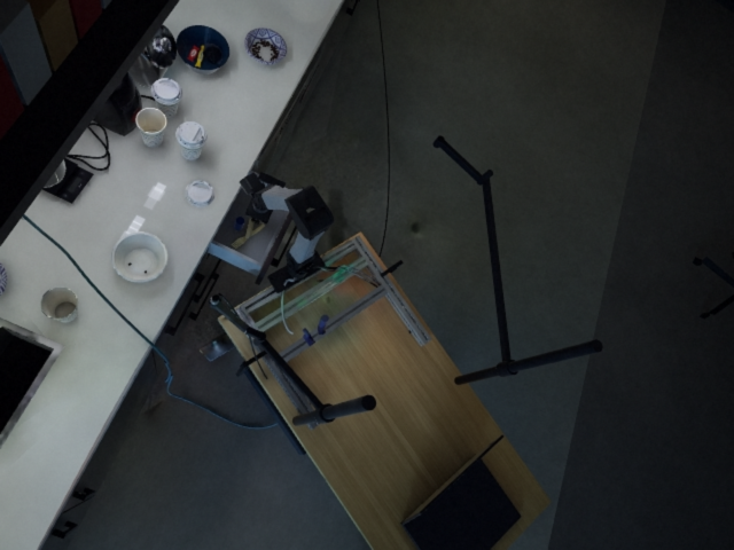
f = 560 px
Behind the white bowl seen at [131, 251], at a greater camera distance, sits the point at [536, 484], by thirty-two centimetres.
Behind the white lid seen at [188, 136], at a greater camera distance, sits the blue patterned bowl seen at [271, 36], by thirty-two centimetres.
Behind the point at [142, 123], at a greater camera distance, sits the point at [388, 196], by one hundred thirty centimetres.
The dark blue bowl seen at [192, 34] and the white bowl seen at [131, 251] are seventy-nine centimetres apart.
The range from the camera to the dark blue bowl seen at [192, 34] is one hundred ninety-two centimetres.
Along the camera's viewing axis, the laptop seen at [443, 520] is one hundred eighty-four centimetres out.
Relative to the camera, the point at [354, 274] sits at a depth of one hundred ninety-nine centimetres.
